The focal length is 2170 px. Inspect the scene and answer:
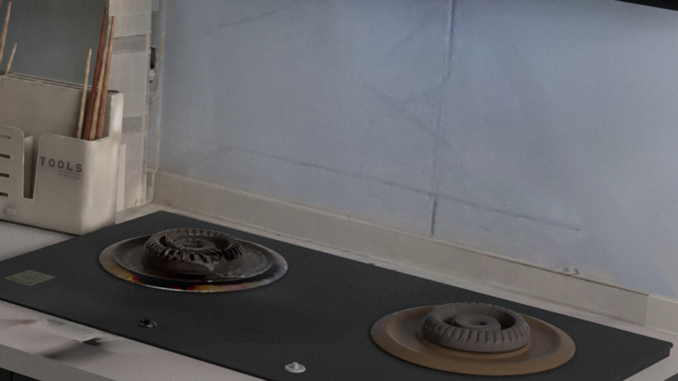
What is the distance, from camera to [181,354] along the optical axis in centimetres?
231.0

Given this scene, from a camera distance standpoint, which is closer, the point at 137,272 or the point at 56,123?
the point at 137,272

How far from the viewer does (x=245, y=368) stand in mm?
2273

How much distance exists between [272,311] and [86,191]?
36.6cm

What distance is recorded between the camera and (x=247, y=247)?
2.669 m

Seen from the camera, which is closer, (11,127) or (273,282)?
(273,282)

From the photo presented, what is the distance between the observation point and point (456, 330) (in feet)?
7.711

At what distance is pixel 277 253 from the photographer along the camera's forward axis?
2.666 m

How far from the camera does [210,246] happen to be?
2.595 m

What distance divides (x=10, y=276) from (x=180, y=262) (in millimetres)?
198

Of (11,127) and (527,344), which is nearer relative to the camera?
(527,344)

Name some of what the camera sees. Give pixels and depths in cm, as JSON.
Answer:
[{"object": "pale chopstick", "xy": [83, 98], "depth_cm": 271.4}, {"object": "red brown chopstick", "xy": [87, 127], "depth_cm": 271.1}, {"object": "burner", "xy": [203, 246], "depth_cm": 260.1}]

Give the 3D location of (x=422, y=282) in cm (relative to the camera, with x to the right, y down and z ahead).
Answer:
(10.0, 11.0, 258.9)

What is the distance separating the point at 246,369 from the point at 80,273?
35.1 cm

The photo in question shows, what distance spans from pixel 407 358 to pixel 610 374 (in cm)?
21.9

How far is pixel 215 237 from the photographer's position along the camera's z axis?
8.634ft

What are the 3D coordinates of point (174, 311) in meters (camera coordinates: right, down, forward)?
(-0.185, 0.136, 2.432)

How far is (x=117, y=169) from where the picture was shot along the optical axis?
274.8 cm
